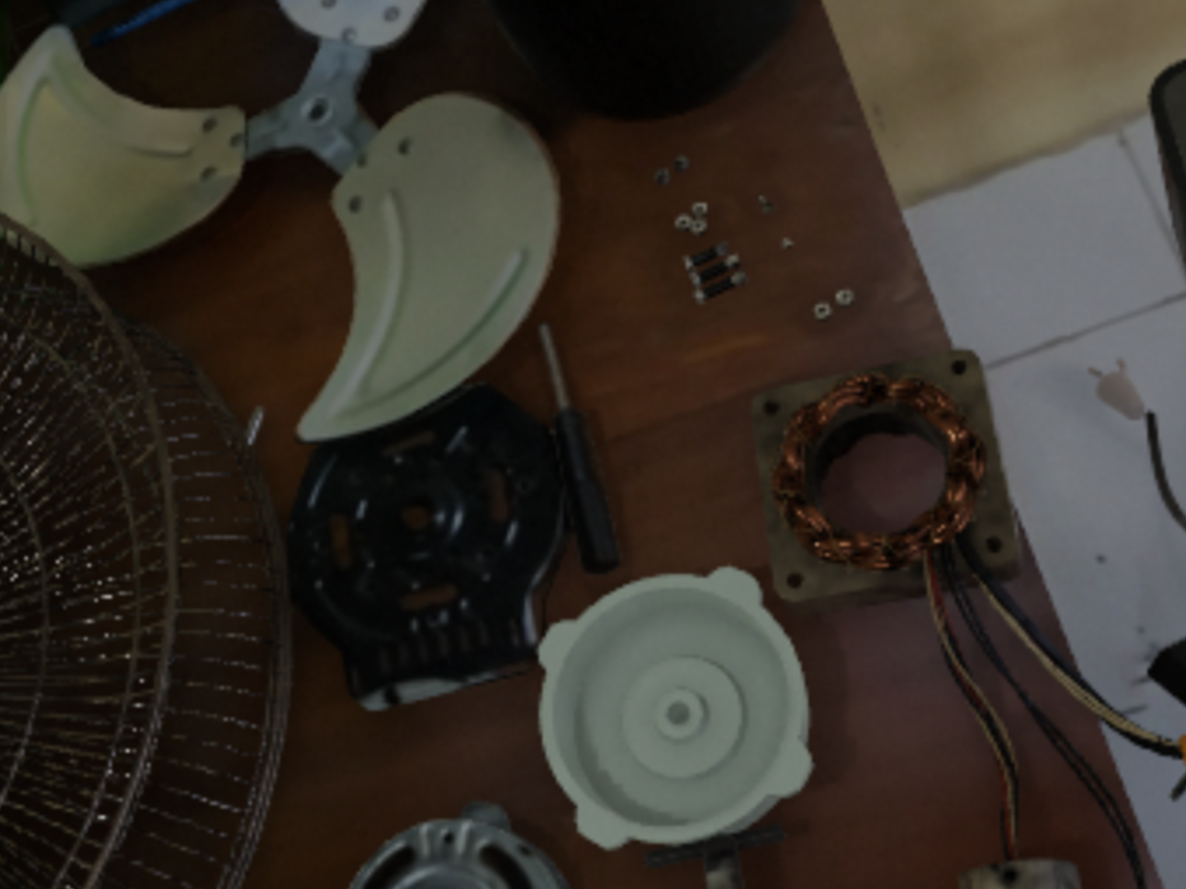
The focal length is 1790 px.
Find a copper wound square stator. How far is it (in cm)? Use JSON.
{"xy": [806, 561], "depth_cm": 72.3}
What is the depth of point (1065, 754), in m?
0.679
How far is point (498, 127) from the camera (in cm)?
89.5
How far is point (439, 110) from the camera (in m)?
0.916
